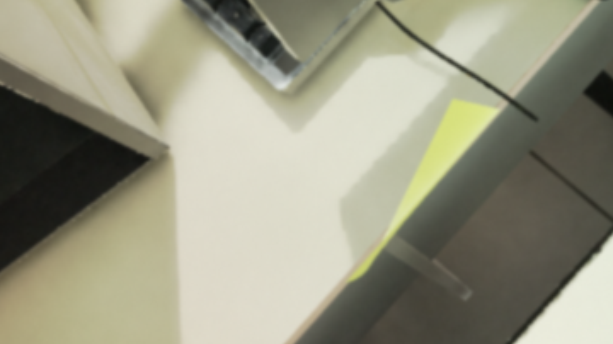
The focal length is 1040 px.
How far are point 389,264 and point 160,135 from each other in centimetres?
24.4

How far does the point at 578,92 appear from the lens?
3.336 feet

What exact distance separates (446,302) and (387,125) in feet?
2.463

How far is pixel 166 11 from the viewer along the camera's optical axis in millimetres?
794

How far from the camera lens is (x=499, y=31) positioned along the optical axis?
2.389ft

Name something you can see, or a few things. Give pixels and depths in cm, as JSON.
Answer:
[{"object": "yellow sticky note", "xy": [450, 140], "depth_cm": 39.0}]

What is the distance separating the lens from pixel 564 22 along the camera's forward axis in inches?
28.27

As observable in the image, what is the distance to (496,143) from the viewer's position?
2.904 ft

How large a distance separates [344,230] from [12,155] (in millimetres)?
229

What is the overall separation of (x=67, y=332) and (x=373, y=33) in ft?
1.027

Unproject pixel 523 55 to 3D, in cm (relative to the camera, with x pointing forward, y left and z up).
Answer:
(72.1, -15.1, 8.1)

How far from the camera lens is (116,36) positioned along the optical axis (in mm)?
801

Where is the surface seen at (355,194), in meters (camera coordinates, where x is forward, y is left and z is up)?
(0.733, -0.034, -0.016)

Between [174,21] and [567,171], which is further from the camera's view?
[567,171]

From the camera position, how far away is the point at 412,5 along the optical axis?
2.451 feet

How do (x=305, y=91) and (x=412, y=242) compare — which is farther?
(x=412, y=242)

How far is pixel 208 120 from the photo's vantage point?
77.0 centimetres

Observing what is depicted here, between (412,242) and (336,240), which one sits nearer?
(336,240)
